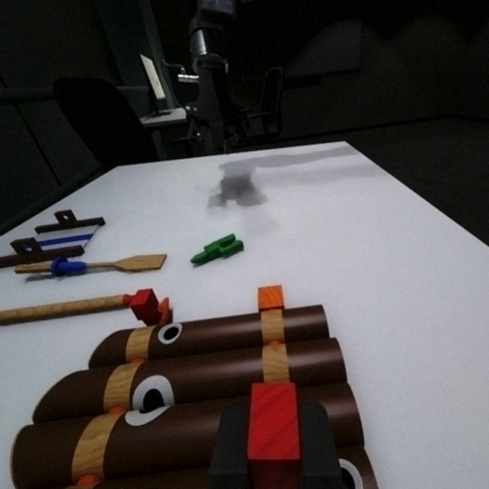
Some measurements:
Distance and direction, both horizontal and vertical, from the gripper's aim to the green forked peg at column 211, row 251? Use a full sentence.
In the wrist camera view, aligning the jaws with the green forked peg at column 211, row 251 takes a move of 7.4 cm left and 0.1 cm up.

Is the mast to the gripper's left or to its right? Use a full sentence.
Compared with the jaws, the mast is off to the left.

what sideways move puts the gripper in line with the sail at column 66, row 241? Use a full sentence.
In the left-right direction, the sail is displaced from the claw by 31.2 cm left.

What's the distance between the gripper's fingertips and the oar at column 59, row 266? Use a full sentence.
The oar at column 59, row 266 sits 34.0 cm from the gripper's fingertips.

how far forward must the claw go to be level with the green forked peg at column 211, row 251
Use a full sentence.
The gripper's remaining advance to be level with the green forked peg at column 211, row 251 is 22.2 cm.

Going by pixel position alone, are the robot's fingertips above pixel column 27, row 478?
Yes.

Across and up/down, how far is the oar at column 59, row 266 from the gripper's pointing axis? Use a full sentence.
The sideways and vertical offset from the gripper's axis to the oar at column 59, row 266 is 25.7 cm left and 1.7 cm down.

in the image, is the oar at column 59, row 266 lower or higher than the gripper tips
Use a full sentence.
In the image, the oar at column 59, row 266 appears higher than the gripper tips.

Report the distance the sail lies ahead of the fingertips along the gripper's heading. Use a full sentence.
To be level with the sail, the gripper must still advance 29.7 cm.

